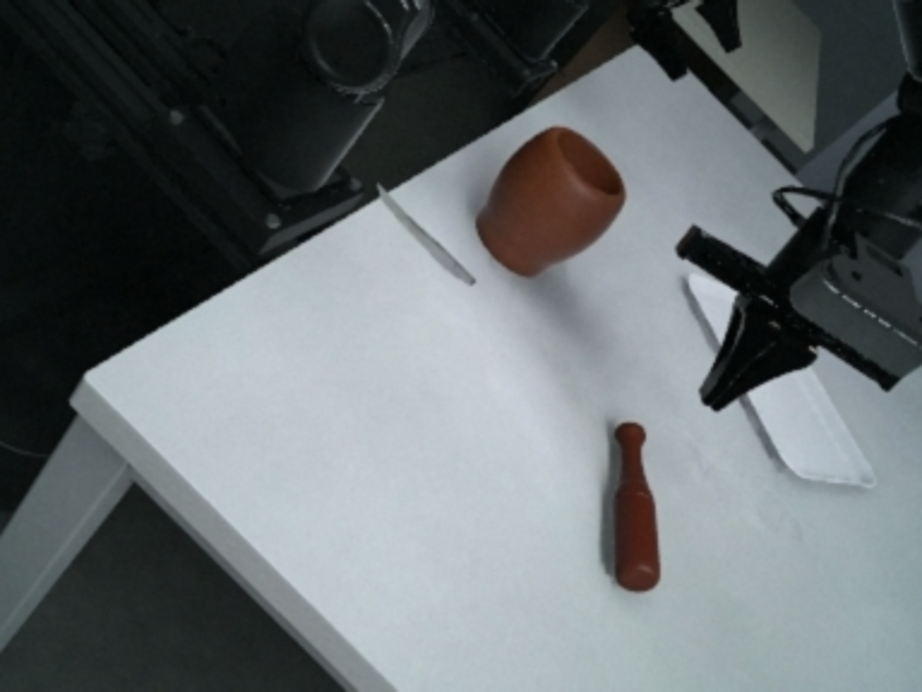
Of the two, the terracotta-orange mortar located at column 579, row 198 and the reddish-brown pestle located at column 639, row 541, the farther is the terracotta-orange mortar.
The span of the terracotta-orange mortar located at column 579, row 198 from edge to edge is 13 cm.
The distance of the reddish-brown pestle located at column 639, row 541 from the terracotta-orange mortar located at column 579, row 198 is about 27 cm.
